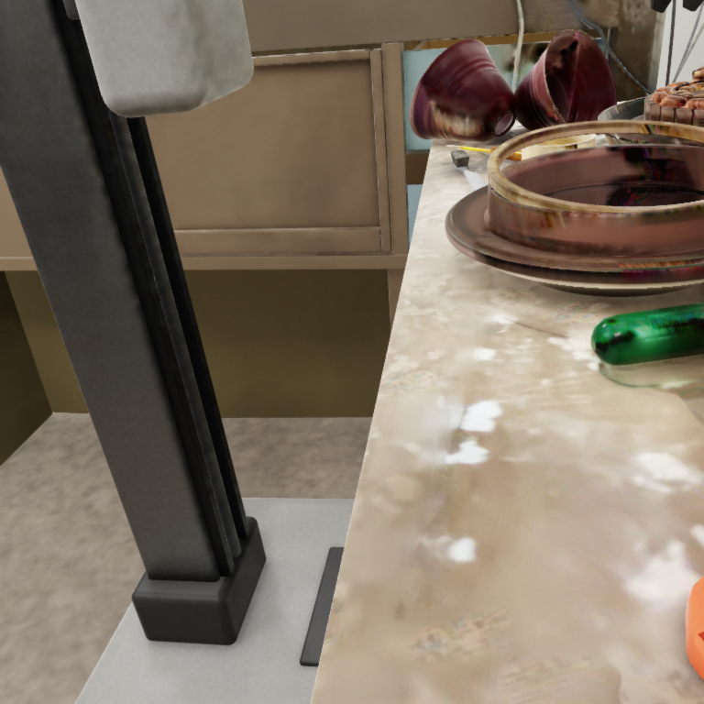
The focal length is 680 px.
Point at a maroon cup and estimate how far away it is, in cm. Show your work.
Location: (439, 108)
Edges: (412, 129), (502, 75)
Size in pixels = sqrt((502 - 412)^2 + (129 - 75)^2) = 105 px
Physical size ≈ 10.8 cm
Distance from the camera = focal length * physical size / size in pixels = 680 * 10.8 / 105 = 69.9 cm
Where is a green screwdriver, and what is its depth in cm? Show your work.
Location: (638, 344)
Edges: (645, 310), (652, 362)
Size in pixels = sqrt((652 - 645)^2 + (362 - 310)^2) = 52 px
Physical size ≈ 2.2 cm
Distance from the camera = focal length * physical size / size in pixels = 680 * 2.2 / 52 = 28.8 cm
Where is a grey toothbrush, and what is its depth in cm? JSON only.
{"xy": [457, 159], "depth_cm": 63.0}
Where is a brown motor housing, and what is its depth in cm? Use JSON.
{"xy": [567, 209], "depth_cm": 33.7}
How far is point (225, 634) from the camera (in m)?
0.871
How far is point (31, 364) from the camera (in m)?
1.786
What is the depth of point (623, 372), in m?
0.296
